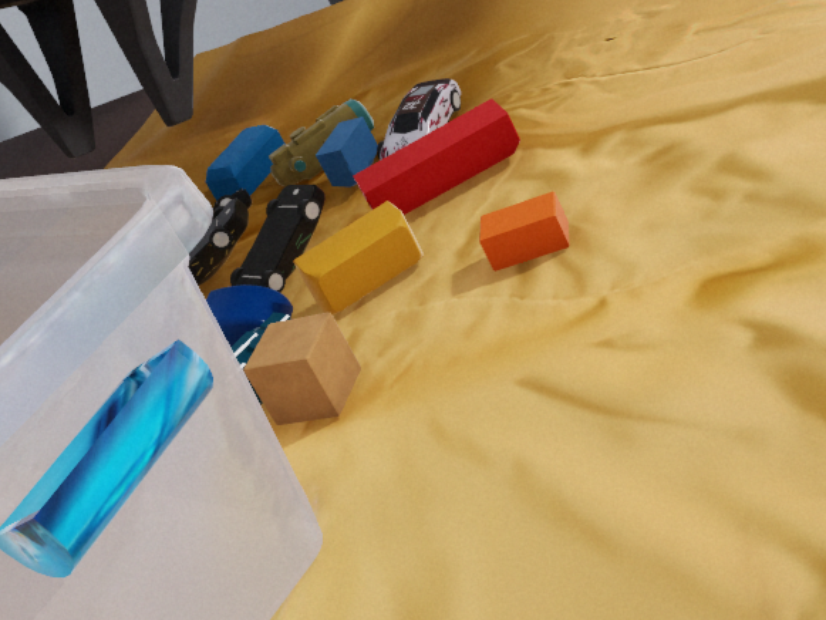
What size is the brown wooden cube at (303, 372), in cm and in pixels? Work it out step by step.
Real size: about 4.5 cm
Edge pixels: (276, 323), (329, 417)
Apparent size = sqrt((329 - 276)^2 + (417 - 323)^2) = 108 px
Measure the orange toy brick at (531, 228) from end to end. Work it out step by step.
Real size: about 3.7 cm
Edge pixels: (481, 245), (566, 217)
Apparent size = sqrt((566 - 481)^2 + (245 - 217)^2) = 89 px
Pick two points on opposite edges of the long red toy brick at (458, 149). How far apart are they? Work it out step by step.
Real size: about 7.6 cm
Edge pixels: (367, 201), (511, 121)
Apparent size = sqrt((511 - 367)^2 + (201 - 121)^2) = 165 px
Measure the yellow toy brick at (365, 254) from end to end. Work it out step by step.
Real size: about 5.1 cm
Edge pixels: (310, 290), (409, 227)
Apparent size = sqrt((409 - 310)^2 + (290 - 227)^2) = 117 px
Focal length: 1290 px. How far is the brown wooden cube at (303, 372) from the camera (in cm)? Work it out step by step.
Depth = focal length * real size / apparent size = 1290 * 4.5 / 108 = 53.8 cm
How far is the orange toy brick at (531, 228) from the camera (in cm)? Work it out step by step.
Depth = focal length * real size / apparent size = 1290 * 3.7 / 89 = 53.6 cm
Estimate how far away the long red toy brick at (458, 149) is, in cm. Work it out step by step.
Depth = focal length * real size / apparent size = 1290 * 7.6 / 165 = 59.4 cm
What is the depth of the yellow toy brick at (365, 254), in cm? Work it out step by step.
Depth = focal length * real size / apparent size = 1290 * 5.1 / 117 = 56.2 cm
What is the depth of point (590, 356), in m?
0.46
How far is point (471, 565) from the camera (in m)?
0.40
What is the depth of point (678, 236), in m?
0.49
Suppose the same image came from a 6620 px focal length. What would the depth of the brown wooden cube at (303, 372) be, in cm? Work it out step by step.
Depth = focal length * real size / apparent size = 6620 * 4.5 / 108 = 275.8 cm
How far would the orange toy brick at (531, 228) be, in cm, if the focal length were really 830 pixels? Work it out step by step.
Depth = focal length * real size / apparent size = 830 * 3.7 / 89 = 34.5 cm
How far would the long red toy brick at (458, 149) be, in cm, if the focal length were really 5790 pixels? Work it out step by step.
Depth = focal length * real size / apparent size = 5790 * 7.6 / 165 = 266.7 cm
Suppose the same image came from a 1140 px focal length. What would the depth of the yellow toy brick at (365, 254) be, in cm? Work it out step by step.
Depth = focal length * real size / apparent size = 1140 * 5.1 / 117 = 49.7 cm
